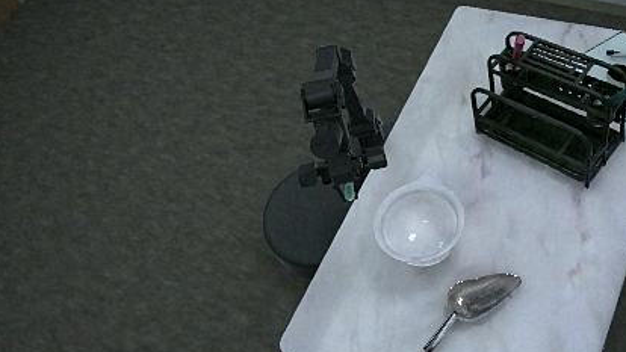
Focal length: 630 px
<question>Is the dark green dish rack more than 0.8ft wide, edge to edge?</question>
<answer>yes</answer>
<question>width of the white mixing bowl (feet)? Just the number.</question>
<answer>0.7</answer>
